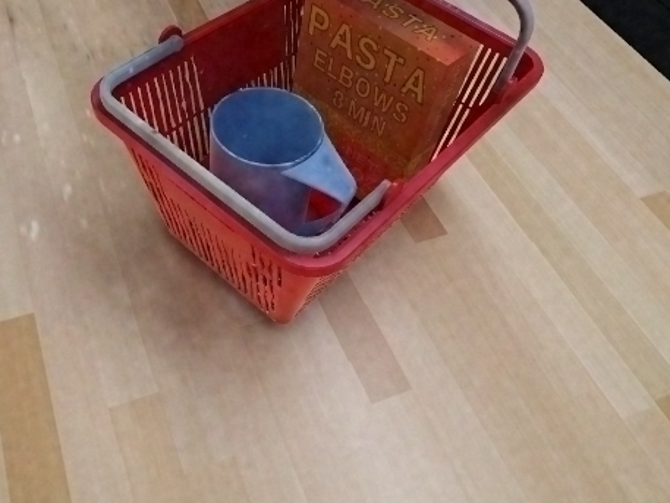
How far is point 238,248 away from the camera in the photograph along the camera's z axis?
1.233 ft

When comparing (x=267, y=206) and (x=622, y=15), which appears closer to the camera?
(x=267, y=206)

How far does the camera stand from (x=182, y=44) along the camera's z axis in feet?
1.29

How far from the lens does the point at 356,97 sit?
0.46 meters

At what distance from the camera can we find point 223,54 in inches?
17.28

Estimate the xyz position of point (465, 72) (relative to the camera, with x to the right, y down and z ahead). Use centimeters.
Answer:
(9.0, -12.5, 42.3)

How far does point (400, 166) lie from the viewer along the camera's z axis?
468 millimetres

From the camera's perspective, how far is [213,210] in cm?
33.0

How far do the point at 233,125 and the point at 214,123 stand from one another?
3.2 cm

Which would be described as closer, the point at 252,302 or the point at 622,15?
the point at 252,302

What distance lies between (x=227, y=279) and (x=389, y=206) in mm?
160

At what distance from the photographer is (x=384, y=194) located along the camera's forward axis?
337 mm

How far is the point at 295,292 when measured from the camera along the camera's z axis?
370mm

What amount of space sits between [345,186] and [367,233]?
8.7 cm

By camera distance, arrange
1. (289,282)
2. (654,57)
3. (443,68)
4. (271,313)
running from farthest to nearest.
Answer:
1. (654,57)
2. (271,313)
3. (443,68)
4. (289,282)

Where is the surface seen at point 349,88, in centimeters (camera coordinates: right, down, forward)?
(1.0, -12.4, 45.6)

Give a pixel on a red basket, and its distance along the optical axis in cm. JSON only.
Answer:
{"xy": [163, 164], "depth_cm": 33.7}

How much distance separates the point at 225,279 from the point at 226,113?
0.412 feet
